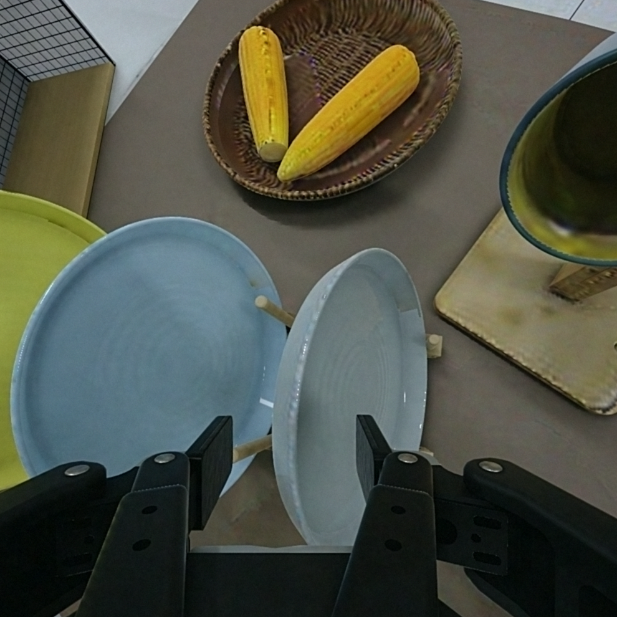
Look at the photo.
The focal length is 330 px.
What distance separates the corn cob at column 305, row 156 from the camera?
About 13.3 in
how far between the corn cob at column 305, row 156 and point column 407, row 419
About 10.5 in
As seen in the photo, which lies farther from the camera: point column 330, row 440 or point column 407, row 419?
Point column 407, row 419
